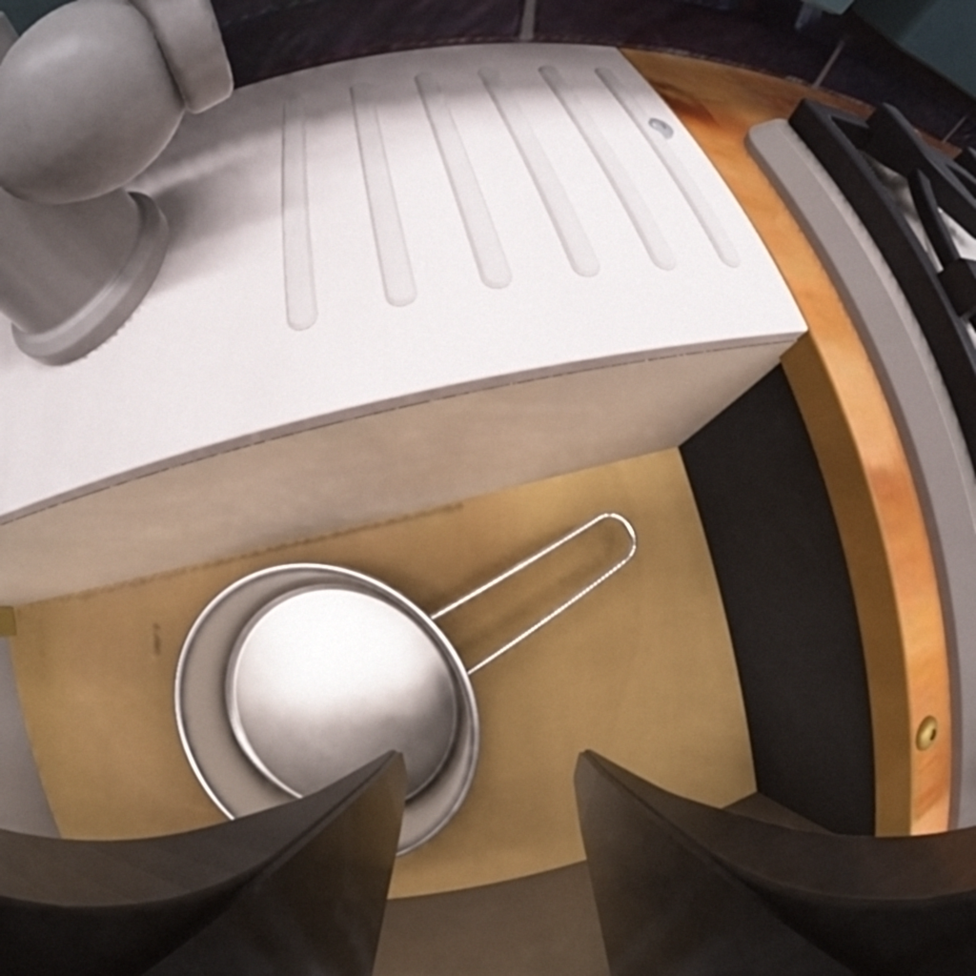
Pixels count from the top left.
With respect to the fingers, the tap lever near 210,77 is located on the left.
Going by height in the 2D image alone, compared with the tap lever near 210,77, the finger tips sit lower.
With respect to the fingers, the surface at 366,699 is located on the left.
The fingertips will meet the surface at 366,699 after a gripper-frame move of 0.044 m to the left, 0.038 m down and 0.052 m forward.
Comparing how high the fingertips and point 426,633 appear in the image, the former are lower.
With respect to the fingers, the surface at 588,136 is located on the right.
